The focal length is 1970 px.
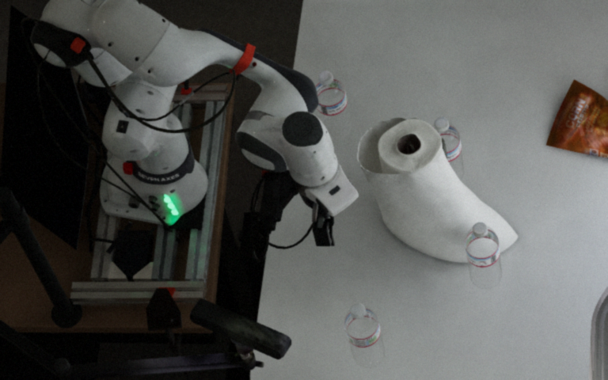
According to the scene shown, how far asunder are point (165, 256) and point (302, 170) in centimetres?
61.9

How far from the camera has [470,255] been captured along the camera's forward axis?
372.3 centimetres

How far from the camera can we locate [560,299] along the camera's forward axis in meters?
3.799

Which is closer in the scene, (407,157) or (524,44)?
(407,157)

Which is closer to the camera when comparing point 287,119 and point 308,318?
point 287,119

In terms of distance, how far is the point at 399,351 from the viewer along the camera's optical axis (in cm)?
379.2

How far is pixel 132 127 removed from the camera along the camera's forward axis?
3683 mm

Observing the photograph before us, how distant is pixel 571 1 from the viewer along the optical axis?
13.606ft

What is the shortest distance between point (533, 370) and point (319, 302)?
44.6cm

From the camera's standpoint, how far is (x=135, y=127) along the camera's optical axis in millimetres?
3684

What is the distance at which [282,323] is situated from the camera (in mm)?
3858

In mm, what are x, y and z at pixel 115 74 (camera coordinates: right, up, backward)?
(-348, 214, -3631)

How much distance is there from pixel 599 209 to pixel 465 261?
0.288m

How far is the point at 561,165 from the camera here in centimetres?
394.9

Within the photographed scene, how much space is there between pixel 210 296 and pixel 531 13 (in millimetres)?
910

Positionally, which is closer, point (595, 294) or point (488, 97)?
point (595, 294)

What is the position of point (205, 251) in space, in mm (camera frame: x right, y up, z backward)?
(-199, -124, -3969)
